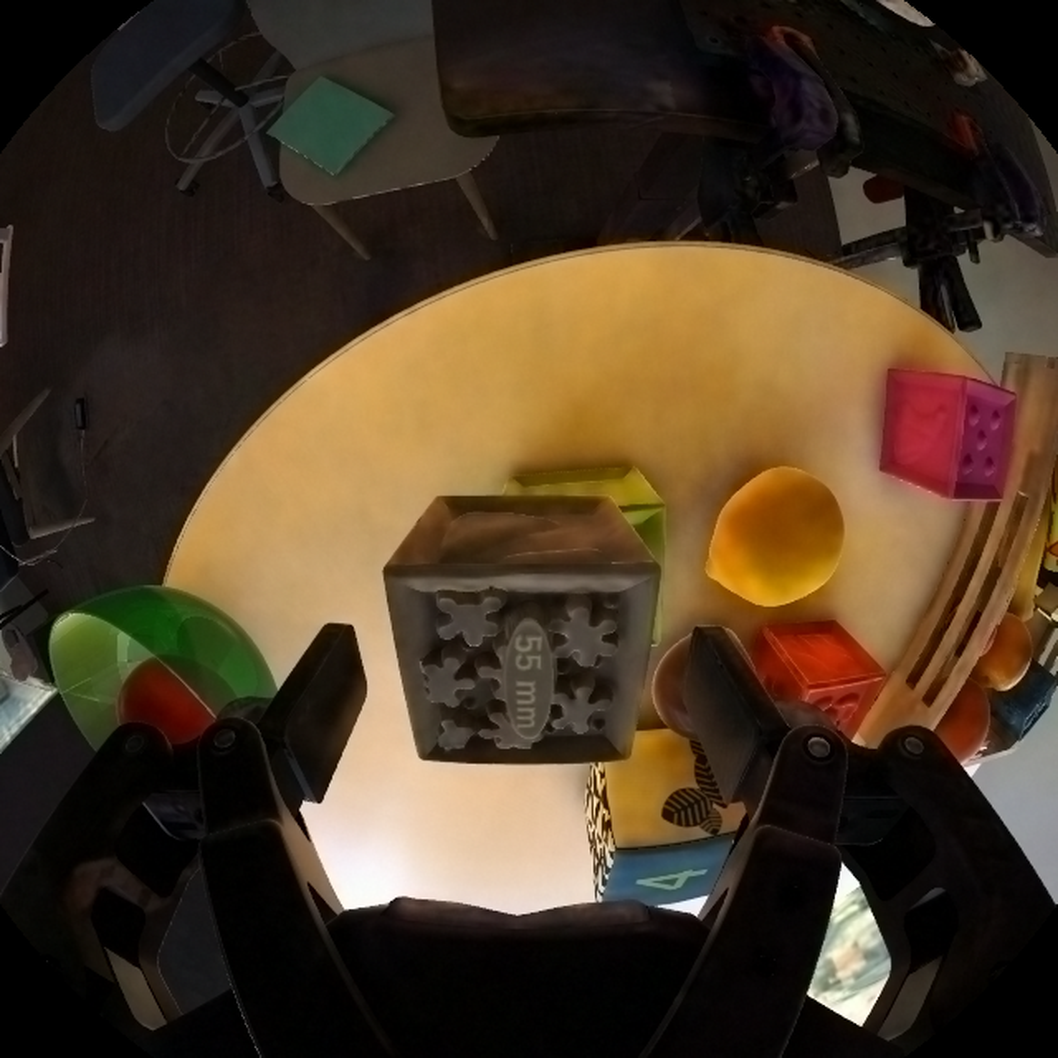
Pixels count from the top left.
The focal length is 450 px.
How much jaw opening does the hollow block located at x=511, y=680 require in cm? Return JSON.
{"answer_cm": 5.3}
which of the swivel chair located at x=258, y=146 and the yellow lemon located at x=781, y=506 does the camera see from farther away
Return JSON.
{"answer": "swivel chair"}
